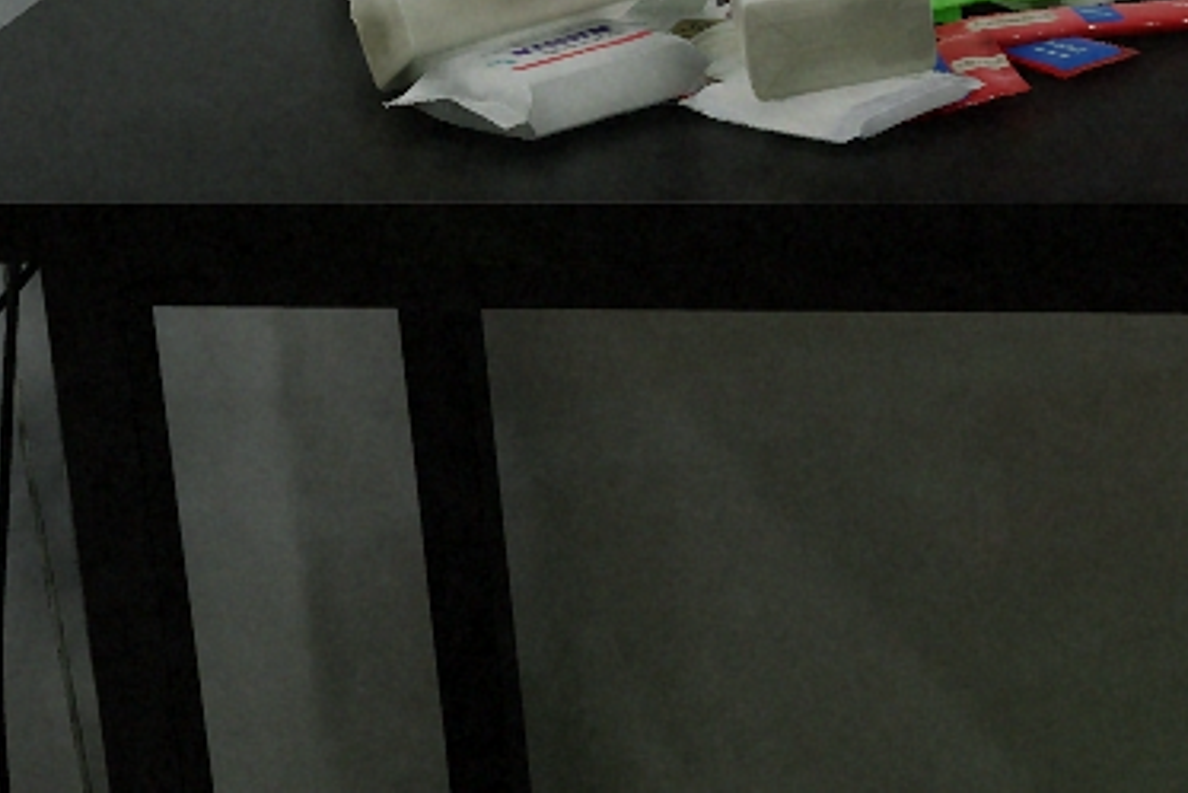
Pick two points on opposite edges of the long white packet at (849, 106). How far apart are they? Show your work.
True span ≈ 11.6 cm
Opposite edges: (694, 110), (938, 105)
Span in pixels = sqrt((938 - 694)^2 + (110 - 105)^2) = 244 px
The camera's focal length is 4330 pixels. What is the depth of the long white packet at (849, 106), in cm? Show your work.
Depth = focal length * true span / span in pixels = 4330 * 11.6 / 244 = 205.9 cm
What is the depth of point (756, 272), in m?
1.95
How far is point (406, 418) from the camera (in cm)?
261.8
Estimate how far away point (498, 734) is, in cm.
259.1
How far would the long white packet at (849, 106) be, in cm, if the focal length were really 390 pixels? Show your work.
Depth = focal length * true span / span in pixels = 390 * 11.6 / 244 = 18.5 cm
